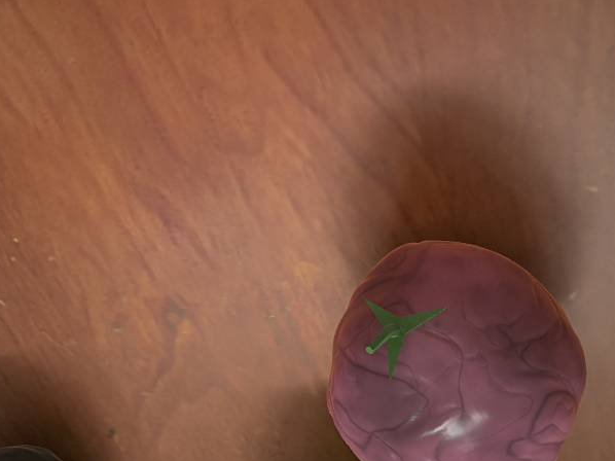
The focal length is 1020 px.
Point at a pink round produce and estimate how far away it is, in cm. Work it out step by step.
Position in the image: (468, 321)
Edge pixels: (339, 321), (570, 432)
Apparent size = √((570 − 339)² + (432 − 321)²) = 256 px
Actual size ≈ 5.0 cm
Depth = focal length × actual size / apparent size = 1020 × 5.0 / 256 = 19.9 cm
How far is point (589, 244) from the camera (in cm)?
23.0
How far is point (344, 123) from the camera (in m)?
0.232
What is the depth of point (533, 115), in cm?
21.9
